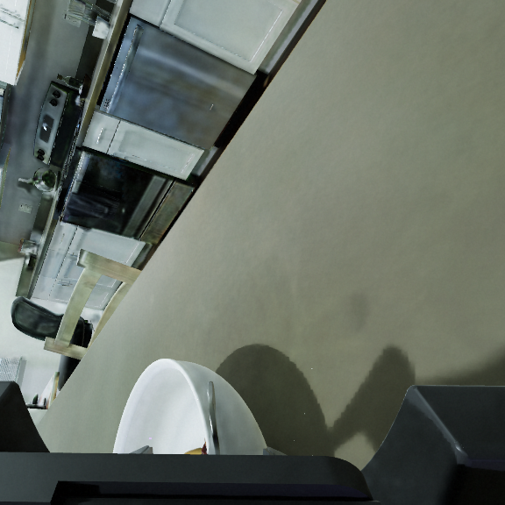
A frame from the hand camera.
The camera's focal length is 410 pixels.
The spot at pixel (471, 225) is positioned to the gripper's right.
To be level with the spot at pixel (471, 225), the gripper must still advance 0.06 metres.
Centering the claw on the spot at pixel (480, 9) means moving it 0.13 metres right and 0.16 metres up.
To aim the arm at the spot at pixel (266, 146), jog it 0.05 metres right and 0.07 metres up.
Along where the gripper points, the separation between its tips and the spot at pixel (480, 9) is 0.11 metres.
Going by the hand-eye camera, the hand must shift toward the spot at pixel (471, 225) up.
